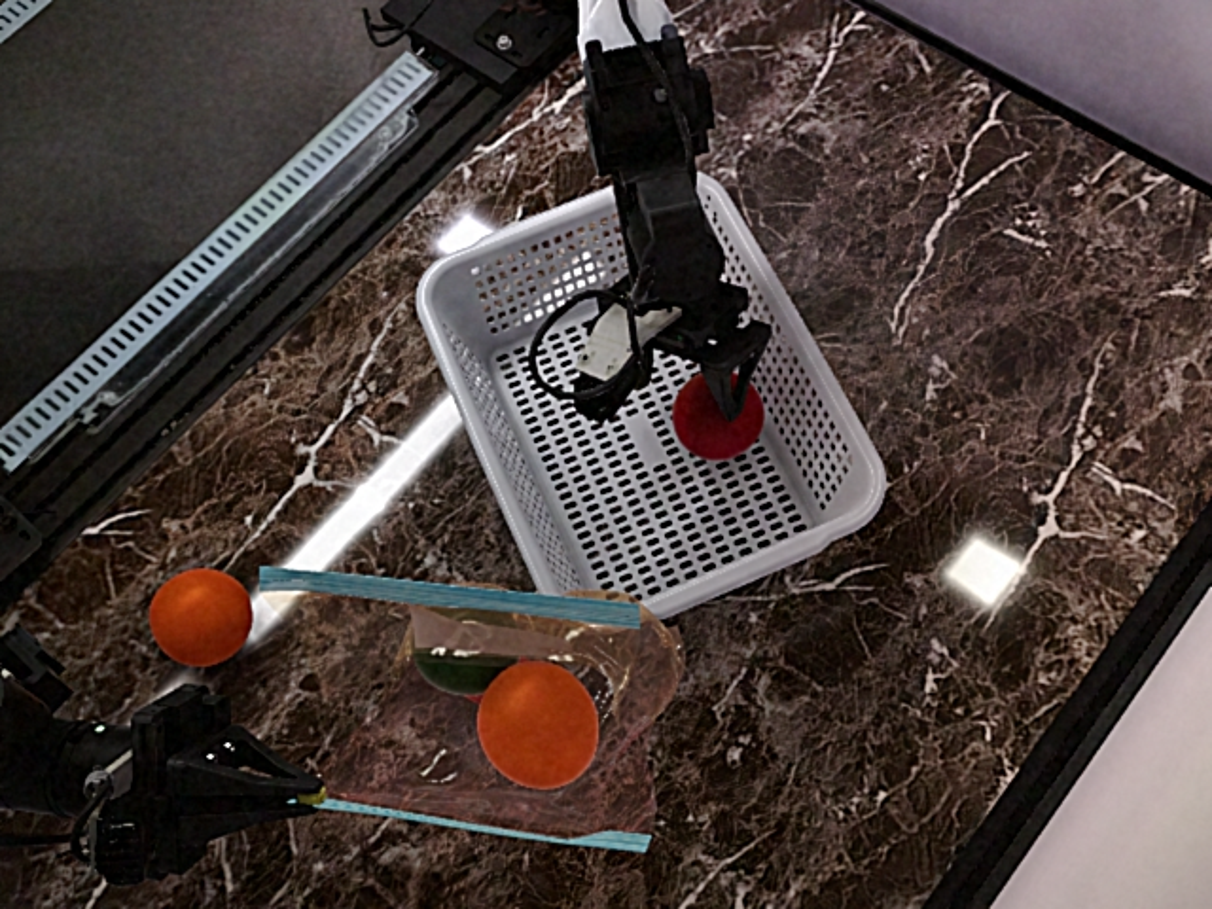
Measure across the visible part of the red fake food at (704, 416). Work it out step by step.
Actual size ≈ 7.3 cm
Edges: (672, 410), (763, 428)
Size in pixels = √((763 - 672)² + (428 - 410)²) = 93 px
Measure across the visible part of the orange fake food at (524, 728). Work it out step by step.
Actual size ≈ 7.4 cm
Edges: (477, 728), (597, 728)
Size in pixels = 597 - 477 = 120 px
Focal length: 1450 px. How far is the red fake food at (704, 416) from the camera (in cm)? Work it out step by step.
Distance from the camera = focal length × actual size / size in pixels = 1450 × 7.3 / 93 = 113.8 cm
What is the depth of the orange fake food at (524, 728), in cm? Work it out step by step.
Distance from the camera = focal length × actual size / size in pixels = 1450 × 7.4 / 120 = 89.4 cm
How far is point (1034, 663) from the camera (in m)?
1.099
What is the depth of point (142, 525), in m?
1.200
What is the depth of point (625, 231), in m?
1.045
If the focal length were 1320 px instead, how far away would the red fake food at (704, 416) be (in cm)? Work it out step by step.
Distance from the camera = focal length × actual size / size in pixels = 1320 × 7.3 / 93 = 103.6 cm
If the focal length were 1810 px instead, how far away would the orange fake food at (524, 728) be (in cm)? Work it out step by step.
Distance from the camera = focal length × actual size / size in pixels = 1810 × 7.4 / 120 = 111.6 cm
